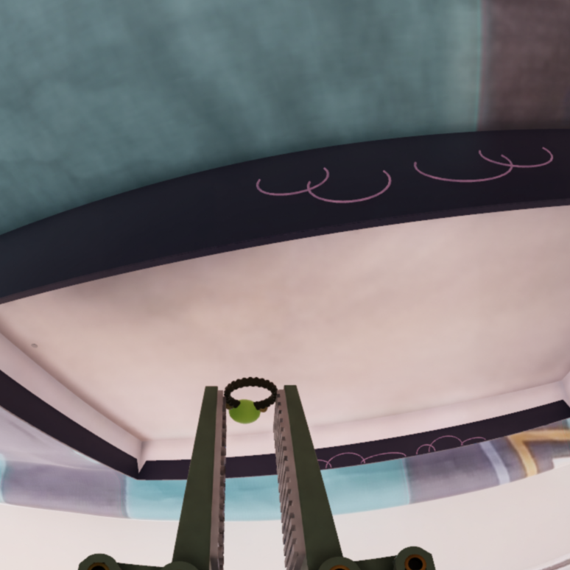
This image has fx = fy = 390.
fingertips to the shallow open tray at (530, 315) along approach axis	1.5 cm.
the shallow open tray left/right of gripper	Right.
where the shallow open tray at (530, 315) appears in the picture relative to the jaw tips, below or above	Above.
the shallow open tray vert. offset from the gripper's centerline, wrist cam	3.5 cm up.
